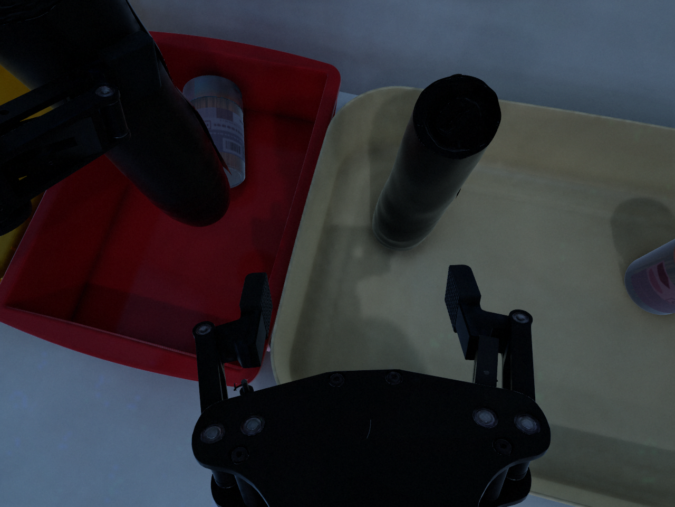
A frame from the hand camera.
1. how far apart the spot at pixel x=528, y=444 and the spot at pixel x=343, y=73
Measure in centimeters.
Roughly 36.1 cm.
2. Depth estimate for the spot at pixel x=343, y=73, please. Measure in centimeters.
Roughly 40.0 cm.
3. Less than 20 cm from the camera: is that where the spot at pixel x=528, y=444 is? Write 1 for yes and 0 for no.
1
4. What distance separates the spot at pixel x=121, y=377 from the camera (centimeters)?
Roughly 34.5 cm.
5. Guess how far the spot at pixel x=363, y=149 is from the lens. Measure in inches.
Roughly 15.0 in.
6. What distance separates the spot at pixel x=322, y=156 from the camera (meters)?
Roughly 0.309 m.
